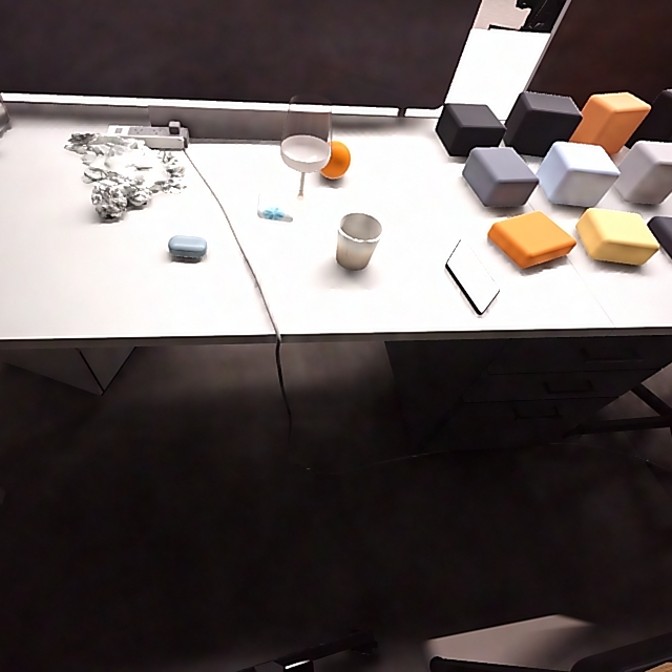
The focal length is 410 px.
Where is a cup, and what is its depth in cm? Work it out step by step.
Position in the image: (368, 233)
Opposite edges: (359, 269), (361, 211)
Span in the image = sqrt((361 - 359)**2 + (269 - 211)**2) = 58 px
Real span ~ 9.8 cm
Distance = focal length * real span / span in the image = 410 * 9.8 / 58 = 69.3 cm
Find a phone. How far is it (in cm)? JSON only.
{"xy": [473, 289], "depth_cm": 69.1}
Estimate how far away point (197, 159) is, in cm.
88.3
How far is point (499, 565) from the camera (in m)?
1.138
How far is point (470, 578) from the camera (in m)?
1.115
